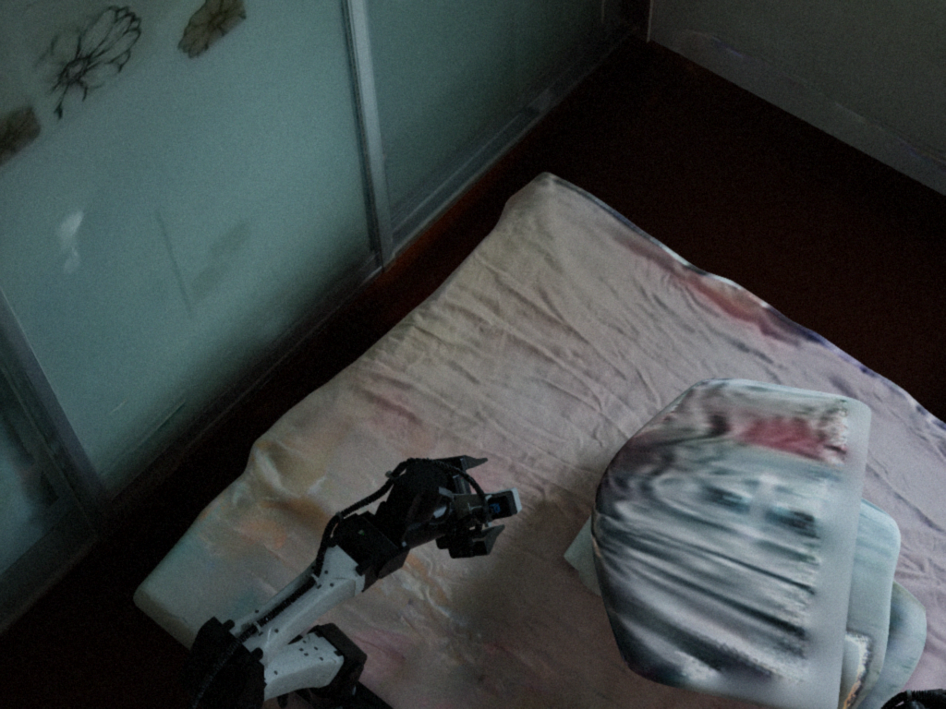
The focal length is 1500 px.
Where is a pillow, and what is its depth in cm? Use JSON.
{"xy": [775, 498], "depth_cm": 216.6}
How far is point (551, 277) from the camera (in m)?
2.553
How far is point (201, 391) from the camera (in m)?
2.777
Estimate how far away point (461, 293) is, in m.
2.537
